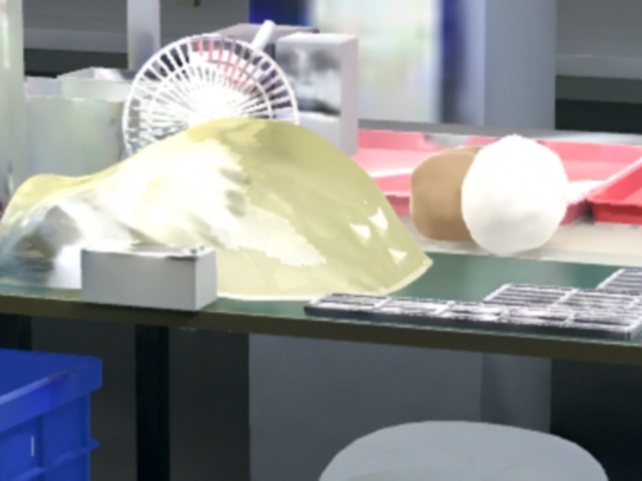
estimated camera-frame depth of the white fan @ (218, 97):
4.16 m.
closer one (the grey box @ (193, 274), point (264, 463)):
The grey box @ (193, 274).
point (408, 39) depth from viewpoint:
5.44 m.
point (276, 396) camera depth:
5.65 m.
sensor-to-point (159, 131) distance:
4.21 m.
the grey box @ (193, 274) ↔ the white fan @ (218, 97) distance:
0.51 m.
